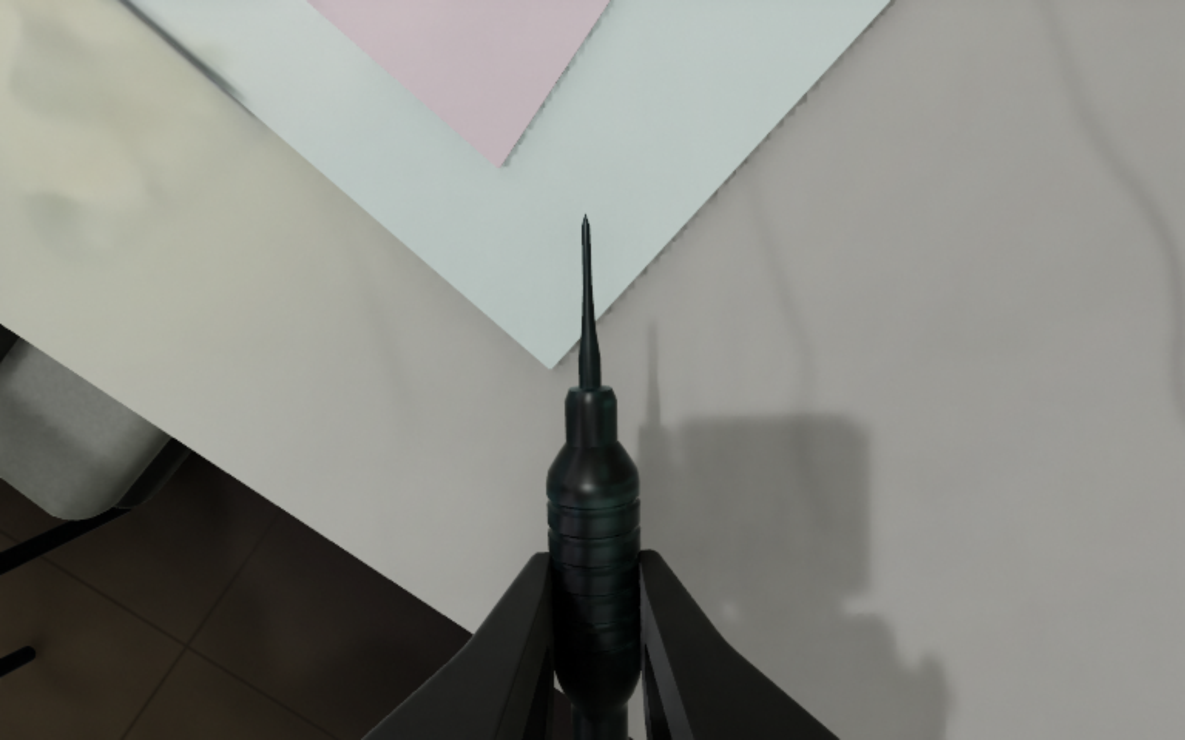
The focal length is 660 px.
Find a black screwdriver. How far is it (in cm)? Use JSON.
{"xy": [579, 489], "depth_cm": 10.0}
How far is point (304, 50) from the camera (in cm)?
15.3
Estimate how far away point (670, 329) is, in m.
0.167
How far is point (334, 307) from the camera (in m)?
0.166
